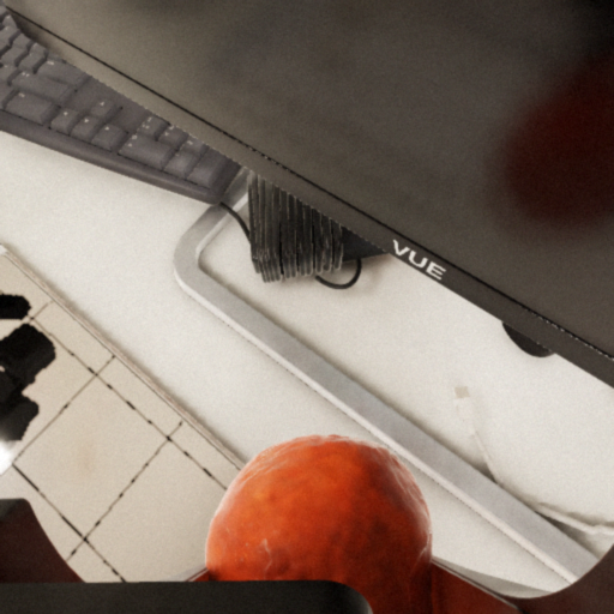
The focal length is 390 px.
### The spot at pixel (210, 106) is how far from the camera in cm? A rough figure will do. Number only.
17

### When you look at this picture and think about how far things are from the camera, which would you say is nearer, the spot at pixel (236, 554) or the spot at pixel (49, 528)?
spot at pixel (236, 554)

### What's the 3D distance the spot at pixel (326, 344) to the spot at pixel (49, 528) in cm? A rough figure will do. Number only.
17

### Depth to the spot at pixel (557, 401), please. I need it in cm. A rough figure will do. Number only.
22

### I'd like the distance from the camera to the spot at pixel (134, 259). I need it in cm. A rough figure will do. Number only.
26

